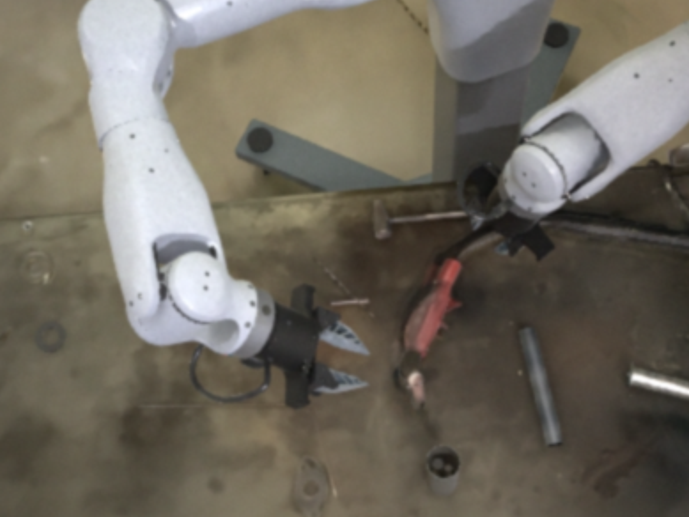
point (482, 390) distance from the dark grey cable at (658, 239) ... 0.31 meters.
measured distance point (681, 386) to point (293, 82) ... 1.42 meters.
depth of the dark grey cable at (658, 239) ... 1.64 meters.
